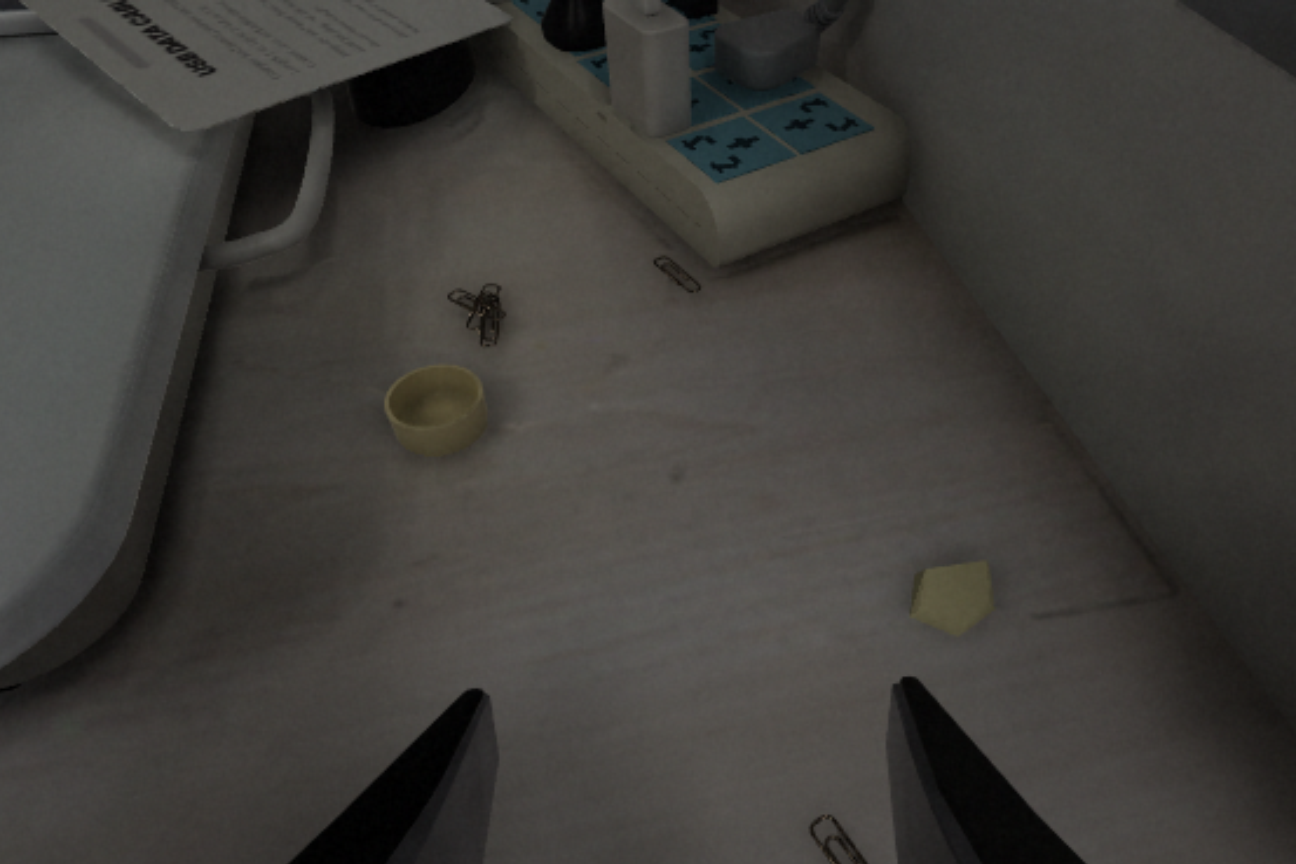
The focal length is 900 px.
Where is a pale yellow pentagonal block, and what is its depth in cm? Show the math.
Location: (957, 602)
Opposite edges: (911, 606), (993, 594)
Size in the image = sqrt((993 - 911)**2 + (606 - 594)**2) = 83 px
Actual size ~ 2.3 cm
Distance from the camera = focal length * actual size / size in the image = 900 * 2.3 / 83 = 24.9 cm
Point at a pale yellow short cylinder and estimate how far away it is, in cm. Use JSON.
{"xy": [427, 394], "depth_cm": 30.0}
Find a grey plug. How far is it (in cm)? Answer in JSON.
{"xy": [748, 43], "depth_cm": 37.5}
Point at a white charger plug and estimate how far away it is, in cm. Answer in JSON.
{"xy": [655, 111], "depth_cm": 34.9}
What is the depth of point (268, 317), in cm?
33.1
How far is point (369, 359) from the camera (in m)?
0.316
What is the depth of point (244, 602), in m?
0.248
